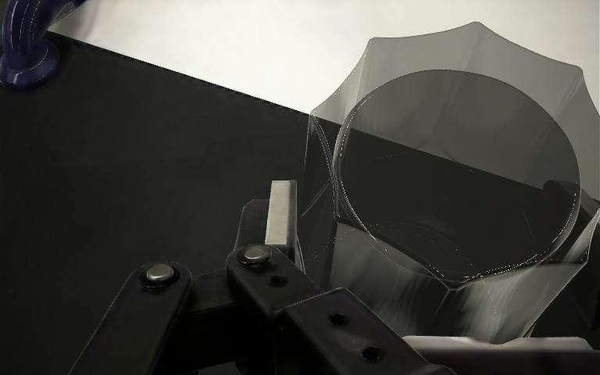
<question>Out of the spot at pixel (5,51) and the spot at pixel (67,298), which is closer in?</question>
<answer>The nearer one is the spot at pixel (67,298).</answer>
<question>Out of the spot at pixel (206,339) and the spot at pixel (376,13), which is closer in?</question>
<answer>The nearer one is the spot at pixel (206,339).</answer>
<question>Out of the spot at pixel (282,102) and the spot at pixel (251,311), which is closer in?</question>
<answer>The nearer one is the spot at pixel (251,311).</answer>
